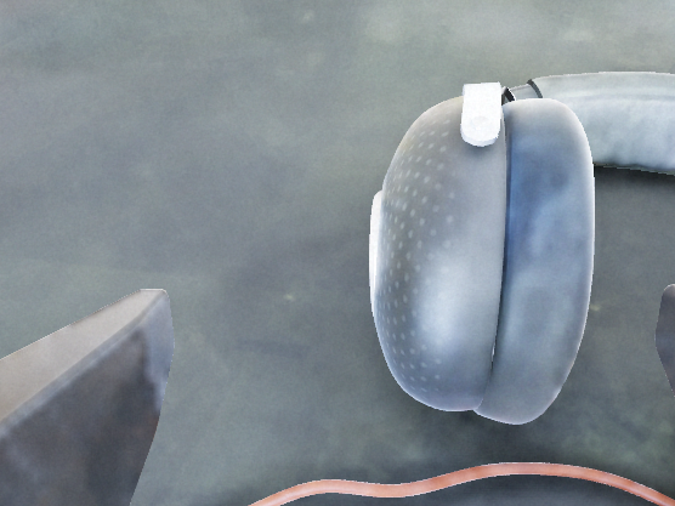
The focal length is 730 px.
Operator: Where along the depth axis is the headphones at x=497, y=285, counting from the camera?
Robot: 18.8 cm.
Operator: Where along the depth axis is the spot at x=293, y=347, counting from the camera?
Robot: 27.9 cm.
Operator: Where along the depth axis is the spot at x=494, y=210, counting from the camera?
Robot: 19.0 cm.
Operator: Where along the depth axis is the spot at x=493, y=231, counting from the camera?
Robot: 18.8 cm.
Operator: Where along the depth axis is the spot at x=613, y=234, counting from the camera?
Robot: 30.9 cm.
